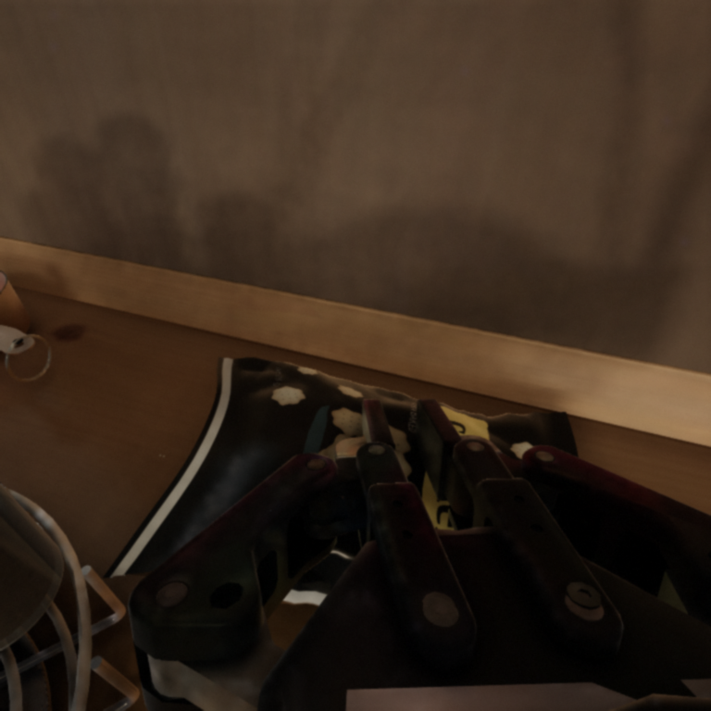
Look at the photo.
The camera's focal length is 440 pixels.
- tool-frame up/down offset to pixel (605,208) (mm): up: 80
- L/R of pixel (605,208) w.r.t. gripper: right
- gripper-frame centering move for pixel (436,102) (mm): right: 19 and up: 120
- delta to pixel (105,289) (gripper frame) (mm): left: 176, up: 27 and forward: 160
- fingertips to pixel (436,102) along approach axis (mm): 39
